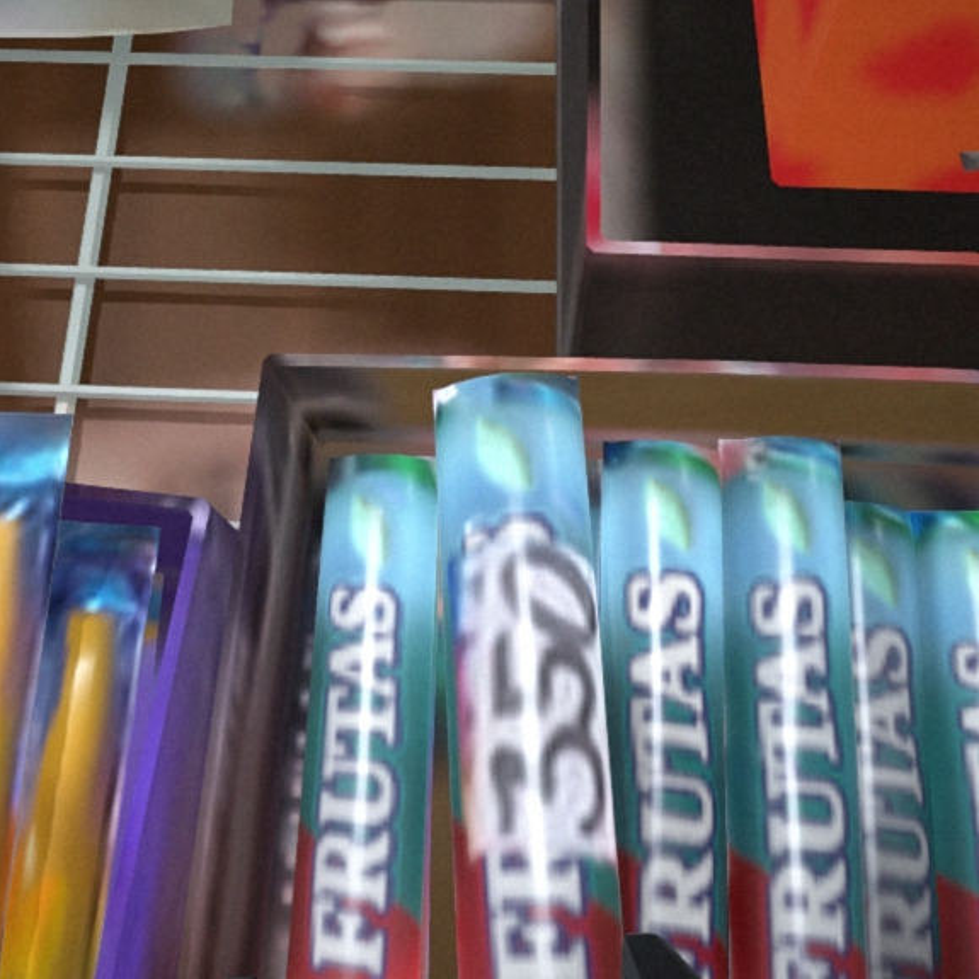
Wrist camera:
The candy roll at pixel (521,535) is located 6 cm from the end effector's fingertips.
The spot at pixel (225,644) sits 7 cm from the gripper's fingertips.
